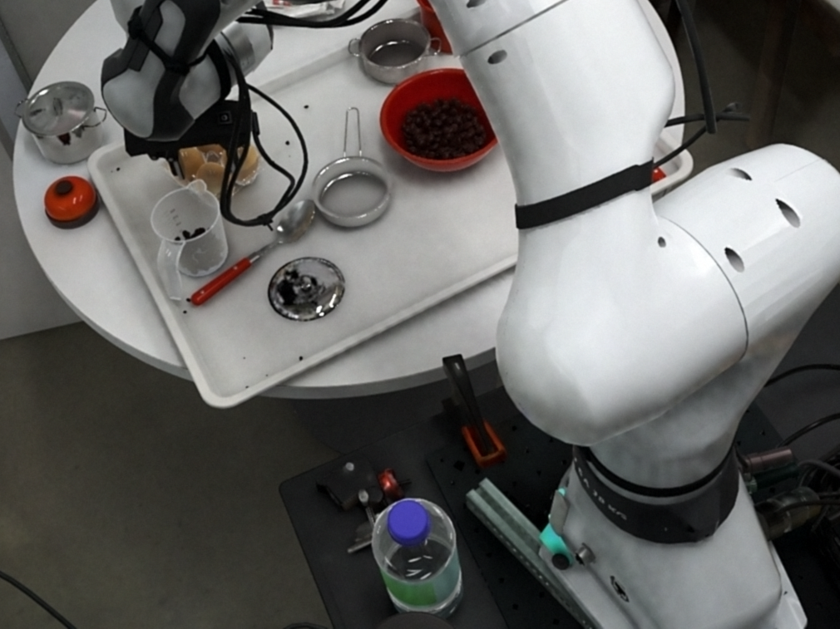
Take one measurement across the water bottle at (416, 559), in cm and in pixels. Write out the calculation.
Physical size ≈ 6.5 cm
Edges: (379, 565), (457, 553)
Size in the image = √((457 - 379)² + (565 - 553)²) = 79 px
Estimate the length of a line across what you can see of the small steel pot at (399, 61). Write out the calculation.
Physical size ≈ 10.0 cm
Edges: (367, 73), (422, 25)
Size in the image = √((422 - 367)² + (73 - 25)²) = 73 px
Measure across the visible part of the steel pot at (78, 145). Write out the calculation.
Physical size ≈ 8.8 cm
Edges: (42, 154), (102, 127)
Size in the image = √((102 - 42)² + (154 - 127)²) = 66 px
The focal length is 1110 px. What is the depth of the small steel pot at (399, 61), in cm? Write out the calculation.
Depth = focal length · physical size / size in the image = 1110 · 10.0 / 73 = 152.1 cm
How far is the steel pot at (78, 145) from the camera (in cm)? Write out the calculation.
Depth = focal length · physical size / size in the image = 1110 · 8.8 / 66 = 148.0 cm
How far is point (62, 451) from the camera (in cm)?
206.5
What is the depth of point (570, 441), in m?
0.66
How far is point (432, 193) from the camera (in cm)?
139.0
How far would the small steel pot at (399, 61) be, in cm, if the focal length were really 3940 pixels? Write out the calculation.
Depth = focal length · physical size / size in the image = 3940 · 10.0 / 73 = 539.7 cm
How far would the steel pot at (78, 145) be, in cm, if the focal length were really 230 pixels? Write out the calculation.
Depth = focal length · physical size / size in the image = 230 · 8.8 / 66 = 30.7 cm
